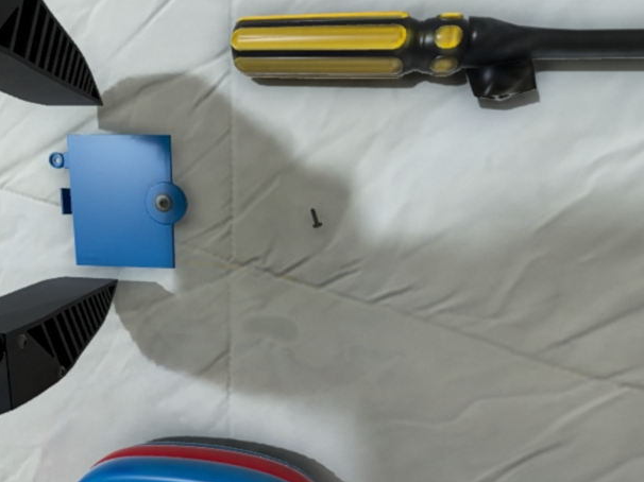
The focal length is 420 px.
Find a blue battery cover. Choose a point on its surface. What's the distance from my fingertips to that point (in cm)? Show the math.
Where the fingertips would meet: at (91, 195), depth ≈ 17.4 cm
Blue battery cover: at (125, 185), depth ≈ 17.6 cm
Ahead = object depth - fingertip depth = 17.6 - 17.4 = 0.2 cm
Right of the fingertips ≈ 1.4 cm
Down from the fingertips ≈ -0.5 cm
Distance = √(ahead² + right² + down²) = √(0.2² + 1.4² + (-0.5)²) = 1.5 cm
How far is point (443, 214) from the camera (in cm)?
15.1
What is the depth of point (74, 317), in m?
0.14
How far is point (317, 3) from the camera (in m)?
0.15
